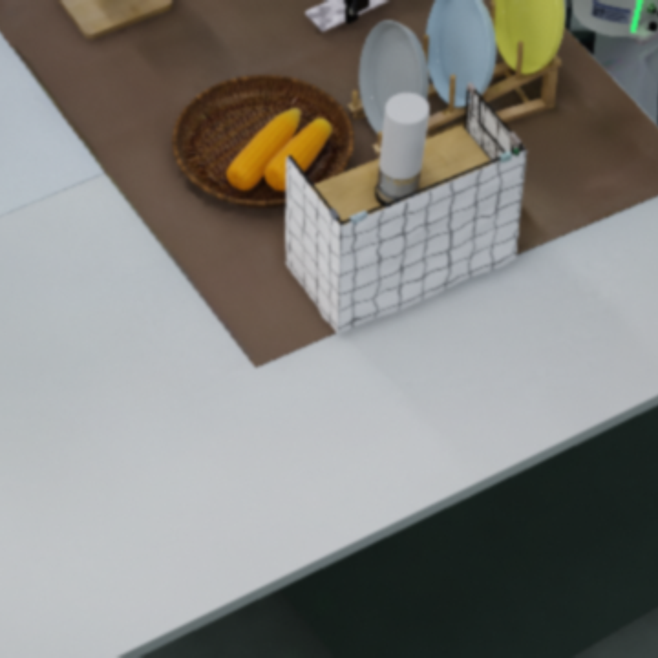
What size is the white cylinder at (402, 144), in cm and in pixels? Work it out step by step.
Physical span ≈ 12.8 cm
Edges: (399, 178), (409, 93)
Span in pixels = √((409 - 399)² + (178 - 93)²) = 86 px
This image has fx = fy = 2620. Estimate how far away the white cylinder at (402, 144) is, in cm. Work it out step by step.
Depth = focal length × physical span / span in pixels = 2620 × 12.8 / 86 = 390.0 cm
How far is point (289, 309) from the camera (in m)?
3.88
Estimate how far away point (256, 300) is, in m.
3.89
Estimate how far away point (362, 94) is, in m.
4.12
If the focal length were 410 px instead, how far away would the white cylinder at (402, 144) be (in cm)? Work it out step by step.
Depth = focal length × physical span / span in pixels = 410 × 12.8 / 86 = 61.0 cm
